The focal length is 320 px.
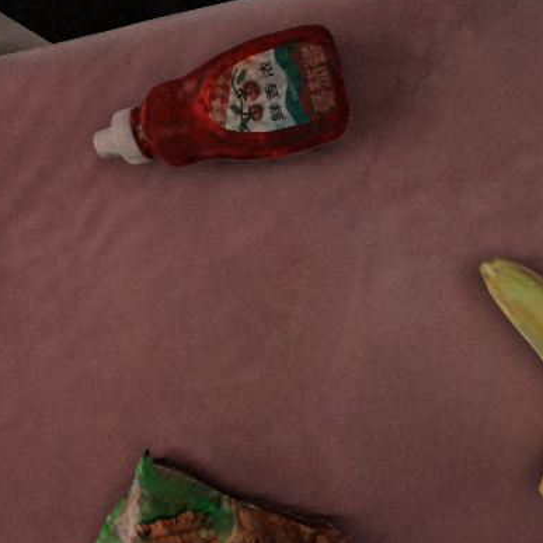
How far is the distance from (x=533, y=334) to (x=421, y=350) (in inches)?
2.71

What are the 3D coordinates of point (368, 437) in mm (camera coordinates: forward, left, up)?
(306, -71, -123)

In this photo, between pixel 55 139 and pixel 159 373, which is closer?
pixel 55 139

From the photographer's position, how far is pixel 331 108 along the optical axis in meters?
0.19

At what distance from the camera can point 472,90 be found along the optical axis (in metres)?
0.23

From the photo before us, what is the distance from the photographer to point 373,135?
0.765 ft

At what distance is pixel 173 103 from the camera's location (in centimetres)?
18.7

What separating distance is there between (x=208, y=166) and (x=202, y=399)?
196 mm

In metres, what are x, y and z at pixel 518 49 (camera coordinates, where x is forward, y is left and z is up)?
(0.218, -0.165, 0.155)

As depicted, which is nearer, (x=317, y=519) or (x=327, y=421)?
(x=327, y=421)

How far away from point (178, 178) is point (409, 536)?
345 millimetres

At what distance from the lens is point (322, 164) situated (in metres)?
0.24

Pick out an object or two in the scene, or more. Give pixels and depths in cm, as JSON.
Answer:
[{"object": "red ketchup bottle", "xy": [256, 80], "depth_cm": 18.4}]

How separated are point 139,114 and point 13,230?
165mm

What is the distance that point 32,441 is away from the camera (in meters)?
0.31

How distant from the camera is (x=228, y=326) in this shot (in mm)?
276

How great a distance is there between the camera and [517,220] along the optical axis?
254 mm
